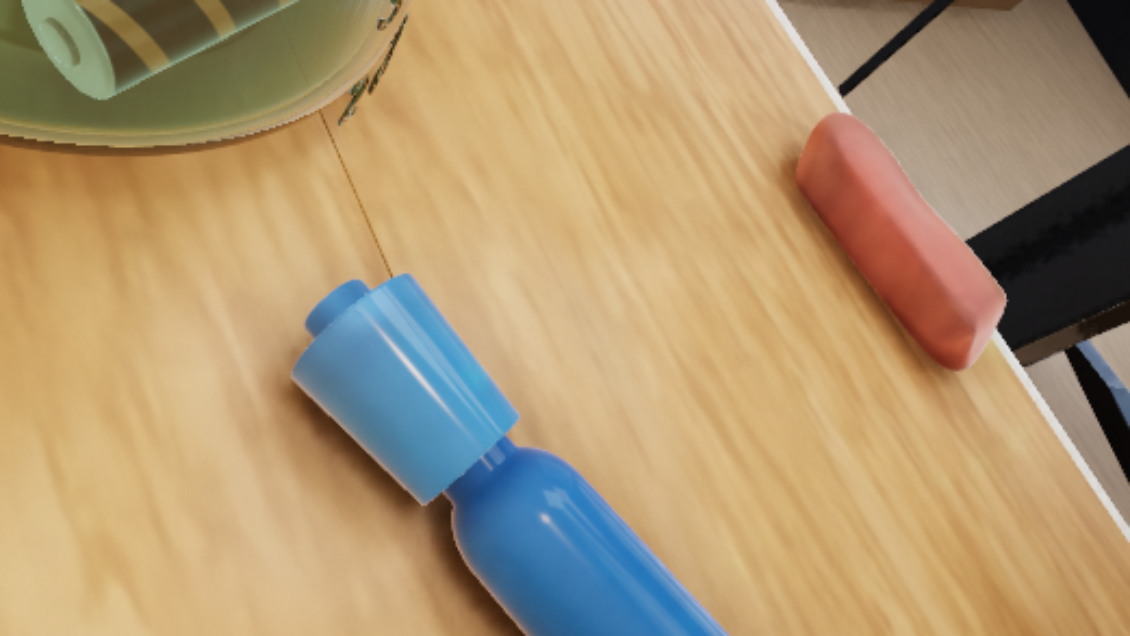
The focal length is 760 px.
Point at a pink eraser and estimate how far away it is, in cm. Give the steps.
Location: (940, 313)
Edge pixels: (811, 134), (985, 347)
Size in pixels = sqrt((985 - 811)**2 + (347 - 134)**2) = 275 px
Actual size ~ 5.4 cm
Depth = focal length * actual size / size in pixels = 760 * 5.4 / 275 = 14.9 cm
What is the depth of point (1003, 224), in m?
0.575
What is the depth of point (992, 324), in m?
0.155
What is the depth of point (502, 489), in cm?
8.2
